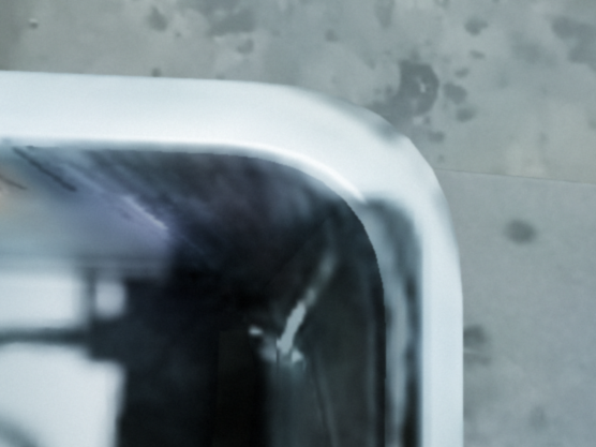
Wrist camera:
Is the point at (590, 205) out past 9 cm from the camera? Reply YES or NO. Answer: YES
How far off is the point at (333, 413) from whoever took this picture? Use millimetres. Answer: I'd estimate 75 mm.
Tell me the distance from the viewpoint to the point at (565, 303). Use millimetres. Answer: The depth is 123 mm.
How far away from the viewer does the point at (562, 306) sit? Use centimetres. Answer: It's roughly 12.3 cm from the lens.
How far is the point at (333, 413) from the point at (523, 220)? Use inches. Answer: Looks like 3.1 in.
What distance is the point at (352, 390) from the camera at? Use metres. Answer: 0.071 m from the camera.
